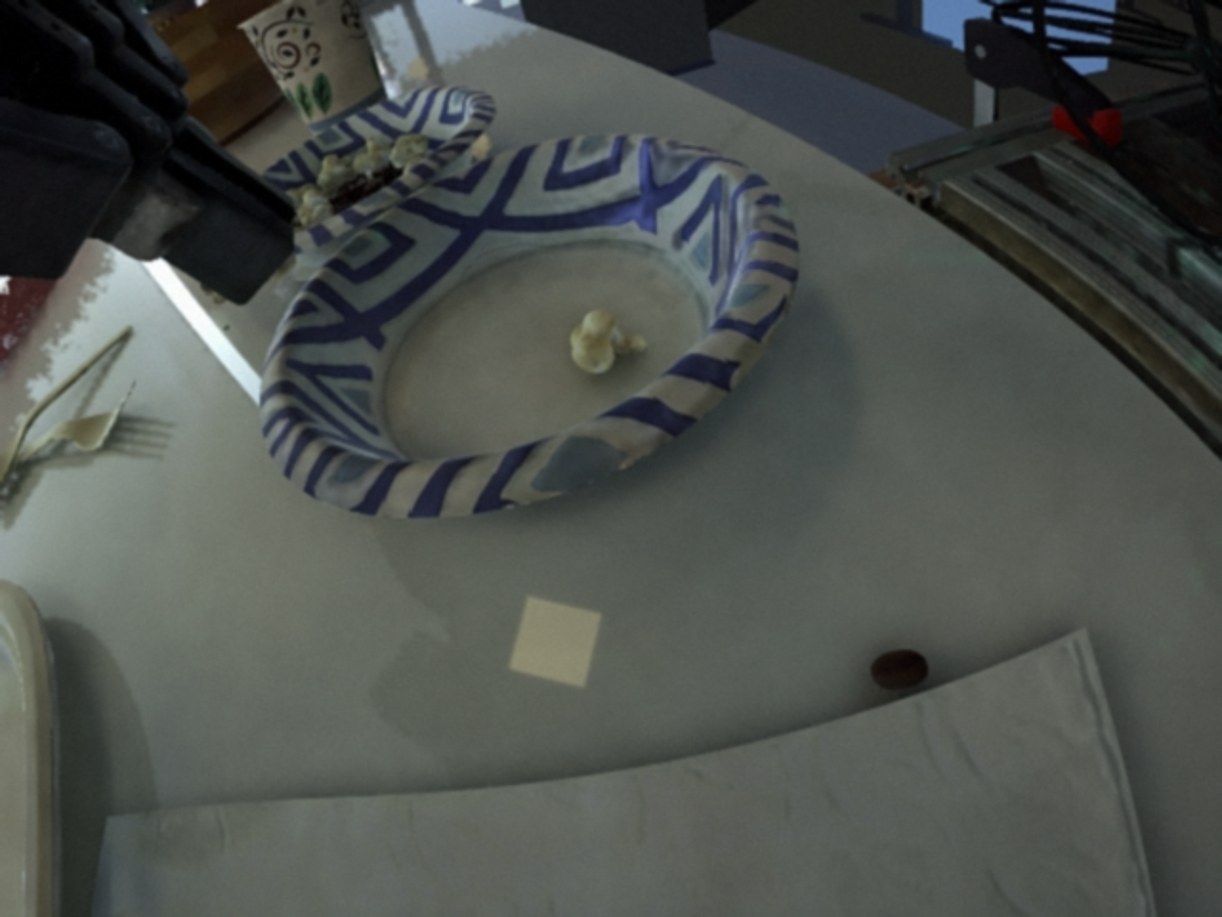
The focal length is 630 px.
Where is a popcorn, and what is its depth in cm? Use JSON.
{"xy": [604, 339], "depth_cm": 16.2}
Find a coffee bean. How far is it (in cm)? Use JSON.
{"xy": [883, 667], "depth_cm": 10.5}
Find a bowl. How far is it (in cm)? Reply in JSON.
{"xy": [484, 325], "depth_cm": 19.7}
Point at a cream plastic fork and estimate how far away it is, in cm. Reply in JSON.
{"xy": [94, 426], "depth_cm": 23.0}
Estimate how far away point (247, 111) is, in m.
0.477
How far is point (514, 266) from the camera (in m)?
0.210
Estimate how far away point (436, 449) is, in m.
0.168
